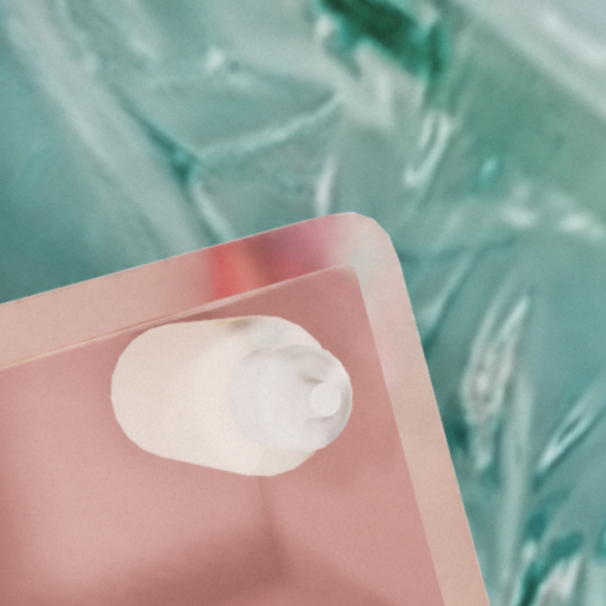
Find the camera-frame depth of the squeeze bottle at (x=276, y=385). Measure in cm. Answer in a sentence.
The camera sees the squeeze bottle at (x=276, y=385) at a depth of 27.1 cm.

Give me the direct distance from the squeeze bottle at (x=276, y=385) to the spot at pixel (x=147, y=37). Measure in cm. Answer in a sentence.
Going straight from the squeeze bottle at (x=276, y=385) to the spot at pixel (x=147, y=37) covers 13.4 cm.

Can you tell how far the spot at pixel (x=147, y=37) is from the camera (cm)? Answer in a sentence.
In camera coordinates, the spot at pixel (x=147, y=37) has a depth of 36.4 cm.

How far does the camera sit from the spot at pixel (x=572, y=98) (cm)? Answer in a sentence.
From where the picture was taken, the spot at pixel (x=572, y=98) is about 41.7 cm away.

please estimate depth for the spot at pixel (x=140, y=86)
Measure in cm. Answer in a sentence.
The distance from the camera to the spot at pixel (x=140, y=86) is 36.3 cm.

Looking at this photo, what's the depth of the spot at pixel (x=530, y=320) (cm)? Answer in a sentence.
The spot at pixel (x=530, y=320) lies at roughly 40.8 cm from the camera.

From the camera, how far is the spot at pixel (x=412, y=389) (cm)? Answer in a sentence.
Seen from the camera, the spot at pixel (x=412, y=389) lies at a depth of 29.6 cm.

